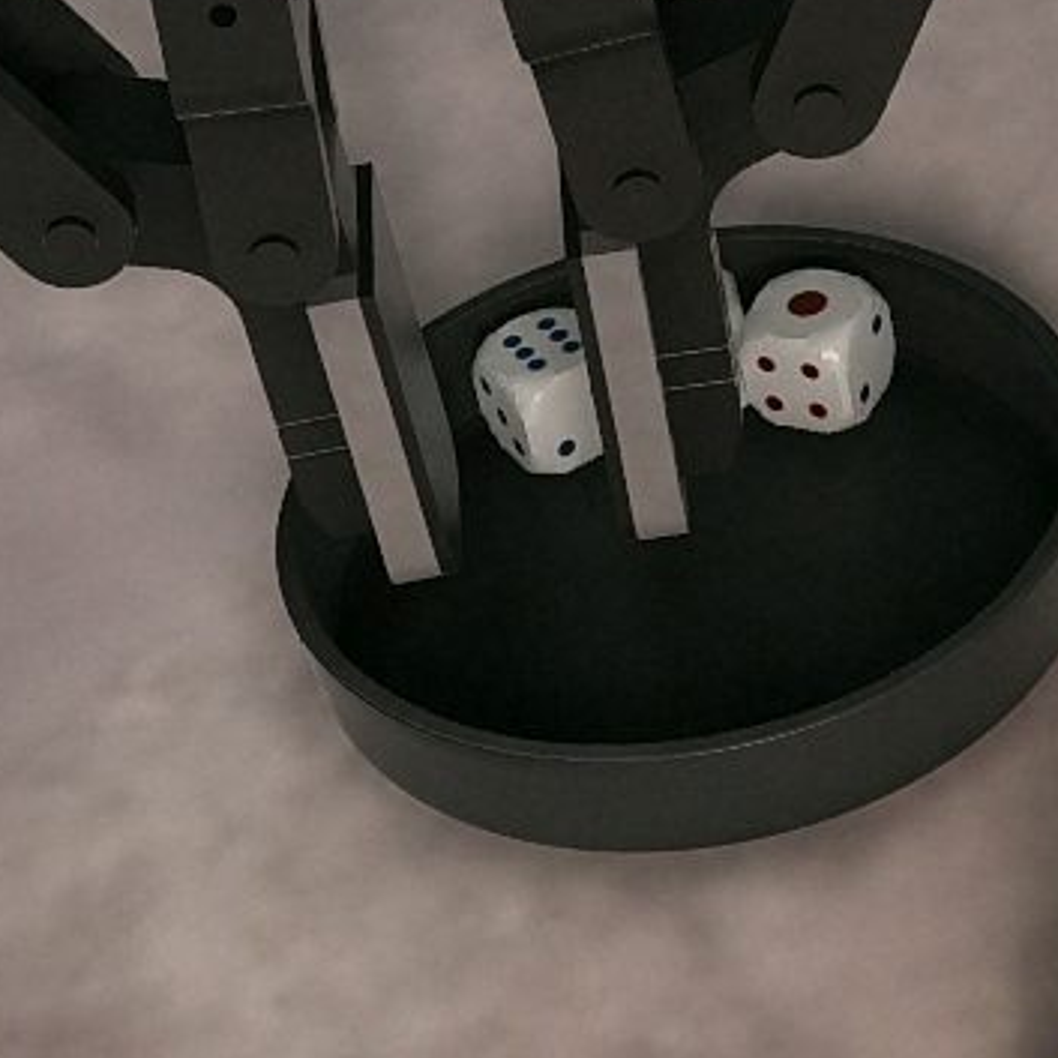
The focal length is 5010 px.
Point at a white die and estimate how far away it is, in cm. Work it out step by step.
Position in the image: (825, 367)
Endpoints: (816, 270), (816, 431)
Apparent span = 431 - 270 = 161 px
True span: about 1.7 cm
Depth = focal length * true span / apparent span = 5010 * 1.7 / 161 = 52.9 cm
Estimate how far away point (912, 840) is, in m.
0.475
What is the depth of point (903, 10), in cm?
45.4
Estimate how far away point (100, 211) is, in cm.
46.4
